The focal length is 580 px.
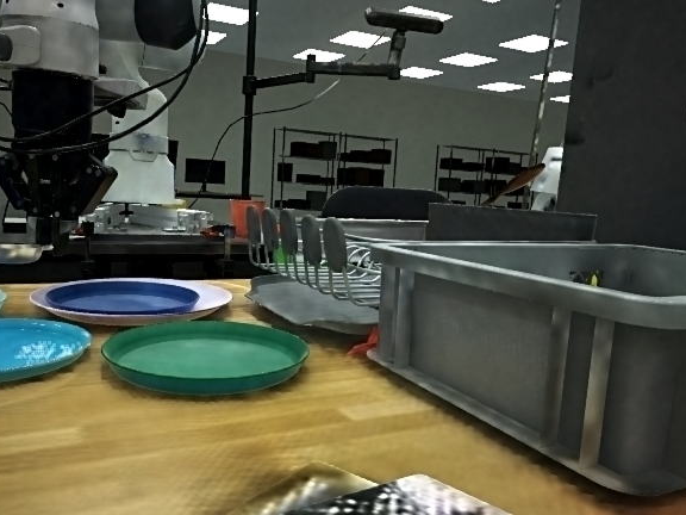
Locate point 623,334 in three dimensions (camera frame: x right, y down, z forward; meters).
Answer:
(0.161, 0.044, 0.343)

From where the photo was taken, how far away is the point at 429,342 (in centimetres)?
50.1

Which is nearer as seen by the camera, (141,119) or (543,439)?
(543,439)

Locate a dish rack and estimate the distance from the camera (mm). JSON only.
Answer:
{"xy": [330, 308], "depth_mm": 709}

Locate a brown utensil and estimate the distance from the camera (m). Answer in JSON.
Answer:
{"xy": [519, 181], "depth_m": 0.868}

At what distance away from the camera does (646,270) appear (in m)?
0.720

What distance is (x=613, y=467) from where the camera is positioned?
352mm

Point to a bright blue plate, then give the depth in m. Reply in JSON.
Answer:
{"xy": [56, 347], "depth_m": 0.538}

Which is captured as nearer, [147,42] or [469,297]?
[469,297]

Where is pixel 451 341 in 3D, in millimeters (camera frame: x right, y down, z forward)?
(88, 68, 475)

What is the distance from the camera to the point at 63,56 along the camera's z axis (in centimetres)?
52.7

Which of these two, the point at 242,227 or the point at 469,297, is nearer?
the point at 469,297

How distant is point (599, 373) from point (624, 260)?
0.437 metres

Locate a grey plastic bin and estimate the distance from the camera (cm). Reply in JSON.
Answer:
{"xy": [652, 423], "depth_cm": 34.9}

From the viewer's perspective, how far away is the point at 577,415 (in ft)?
1.225

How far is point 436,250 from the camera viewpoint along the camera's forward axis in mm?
588

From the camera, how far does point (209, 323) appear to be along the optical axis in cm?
61.1

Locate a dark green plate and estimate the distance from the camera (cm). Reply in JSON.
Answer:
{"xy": [216, 345], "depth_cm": 58.1}

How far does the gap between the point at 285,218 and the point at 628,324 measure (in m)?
0.431

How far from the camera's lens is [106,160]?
1145 mm

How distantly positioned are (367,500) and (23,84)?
19.31 inches

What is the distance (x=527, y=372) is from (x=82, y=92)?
1.563 feet
